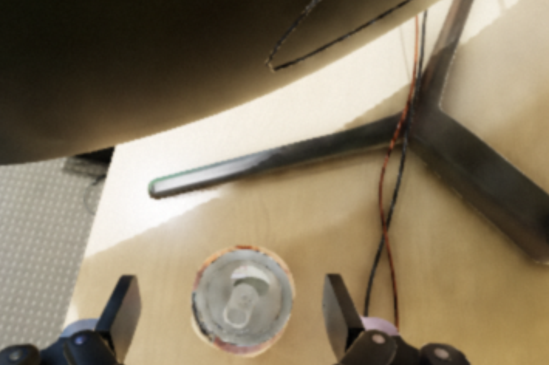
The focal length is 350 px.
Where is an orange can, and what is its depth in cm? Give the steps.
Position in the image: (229, 302)
Edges: (228, 352), (254, 246)
Span in pixels = √((254 − 228)² + (352 − 246)²) = 109 px
Physical span ≈ 6.3 cm
Distance from the camera = focal length × physical span / span in pixels = 350 × 6.3 / 109 = 20.2 cm
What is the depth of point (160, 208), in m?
0.337
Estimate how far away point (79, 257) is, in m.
1.112
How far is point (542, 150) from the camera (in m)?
0.358
